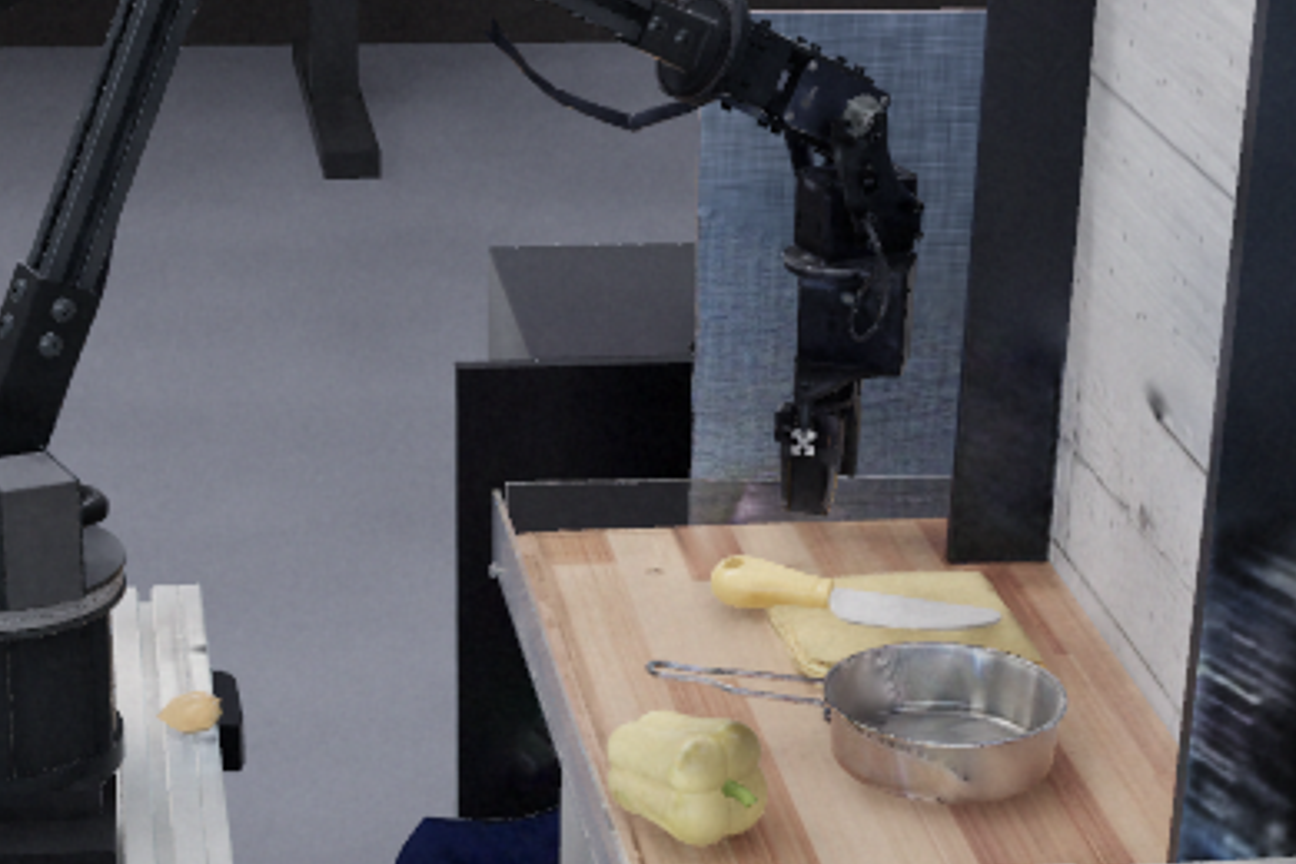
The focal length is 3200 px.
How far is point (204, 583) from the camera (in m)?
2.794
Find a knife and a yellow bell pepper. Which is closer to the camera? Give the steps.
Knife: pixel (872, 609), depth ≈ 142.6 cm
Yellow bell pepper: pixel (669, 779), depth ≈ 122.3 cm
Depths: 122.3 < 142.6
Closer: yellow bell pepper
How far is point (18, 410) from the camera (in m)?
1.181
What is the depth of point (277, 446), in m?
3.101
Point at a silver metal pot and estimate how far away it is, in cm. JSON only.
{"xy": [938, 696], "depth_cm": 135.9}
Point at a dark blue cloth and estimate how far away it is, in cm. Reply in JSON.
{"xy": [436, 859], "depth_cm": 177.9}
